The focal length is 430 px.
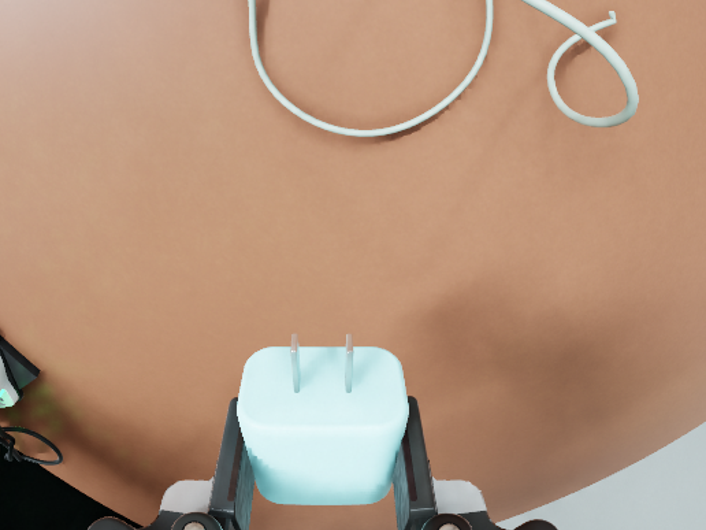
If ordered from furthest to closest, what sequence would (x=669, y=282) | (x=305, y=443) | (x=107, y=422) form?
(x=107, y=422)
(x=669, y=282)
(x=305, y=443)

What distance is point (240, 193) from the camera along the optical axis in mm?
232

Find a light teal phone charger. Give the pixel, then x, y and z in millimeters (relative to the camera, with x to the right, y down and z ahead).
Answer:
(335, 418), at (-4, 36, 97)

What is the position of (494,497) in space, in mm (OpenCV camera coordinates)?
(186, 303, 488)

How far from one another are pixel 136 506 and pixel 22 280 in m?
0.408

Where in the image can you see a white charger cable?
[624, 73]

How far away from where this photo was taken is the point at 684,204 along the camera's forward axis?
24.8 centimetres

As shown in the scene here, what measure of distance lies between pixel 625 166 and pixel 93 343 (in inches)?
15.91

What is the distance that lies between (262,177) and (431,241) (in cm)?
10.6

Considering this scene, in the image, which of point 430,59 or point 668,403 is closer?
point 430,59

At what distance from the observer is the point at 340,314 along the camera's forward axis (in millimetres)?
286

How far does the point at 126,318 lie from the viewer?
283 millimetres

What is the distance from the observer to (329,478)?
0.107 metres

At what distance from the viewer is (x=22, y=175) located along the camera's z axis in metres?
0.214

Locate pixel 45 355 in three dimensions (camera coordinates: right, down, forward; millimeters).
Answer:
(-269, 84, 308)

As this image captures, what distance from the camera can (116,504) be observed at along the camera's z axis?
19.56 inches

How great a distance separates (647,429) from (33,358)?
68.2 centimetres

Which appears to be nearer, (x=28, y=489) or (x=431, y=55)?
(x=431, y=55)

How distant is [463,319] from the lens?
0.294 metres
